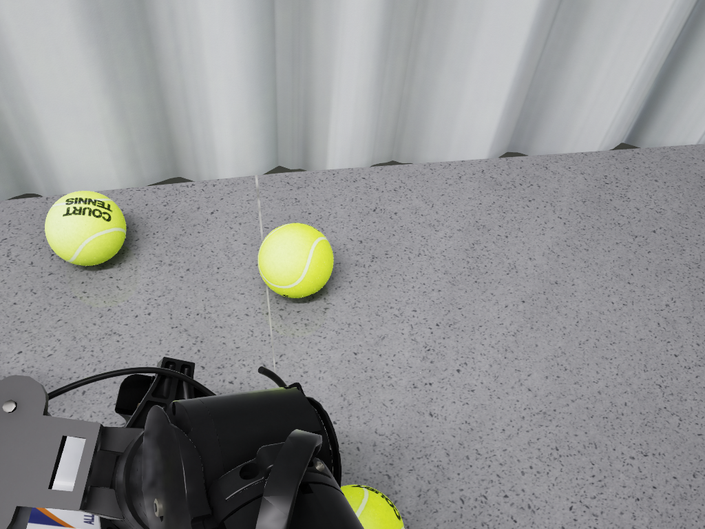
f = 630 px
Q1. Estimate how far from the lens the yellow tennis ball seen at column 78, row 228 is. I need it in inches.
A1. 20.9 inches.

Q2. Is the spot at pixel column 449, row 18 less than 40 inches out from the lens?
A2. yes

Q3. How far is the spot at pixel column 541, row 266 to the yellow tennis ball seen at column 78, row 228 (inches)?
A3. Around 16.9 inches.

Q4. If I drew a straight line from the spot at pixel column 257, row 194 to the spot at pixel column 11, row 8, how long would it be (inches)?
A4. My estimate is 10.5 inches.

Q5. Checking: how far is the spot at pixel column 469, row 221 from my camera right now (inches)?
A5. Somewhere near 25.6 inches.

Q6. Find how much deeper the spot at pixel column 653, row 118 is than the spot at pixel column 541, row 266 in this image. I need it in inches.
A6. Roughly 4.5 inches.

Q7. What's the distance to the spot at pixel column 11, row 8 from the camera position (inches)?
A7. 18.8 inches from the camera.

